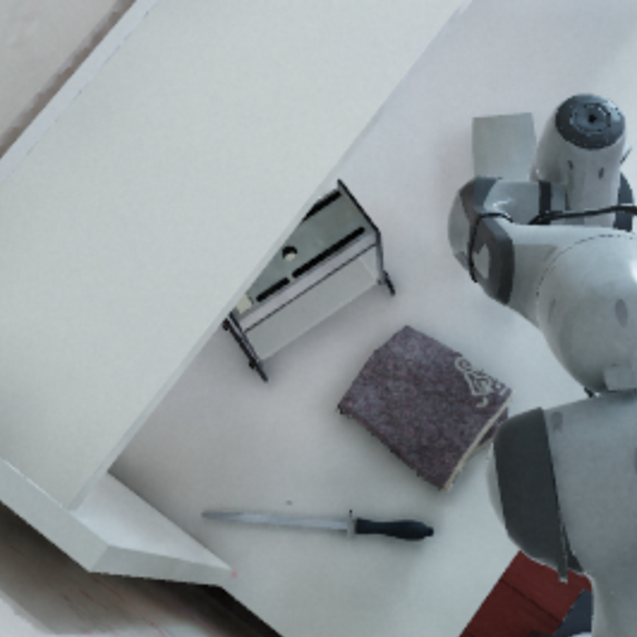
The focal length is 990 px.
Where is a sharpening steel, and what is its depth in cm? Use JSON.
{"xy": [358, 525], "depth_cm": 126.1}
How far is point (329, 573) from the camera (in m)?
1.27
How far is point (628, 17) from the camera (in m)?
1.45
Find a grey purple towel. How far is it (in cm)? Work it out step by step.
Position in the image: (398, 396)
Opposite edges: (366, 363), (486, 447)
Apparent size = √((486 - 366)² + (447 - 363)²) = 146 px
Actual size ≈ 19.2 cm
Distance = focal length · actual size / apparent size = 990 · 19.2 / 146 = 130.2 cm
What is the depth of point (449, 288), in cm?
135.6
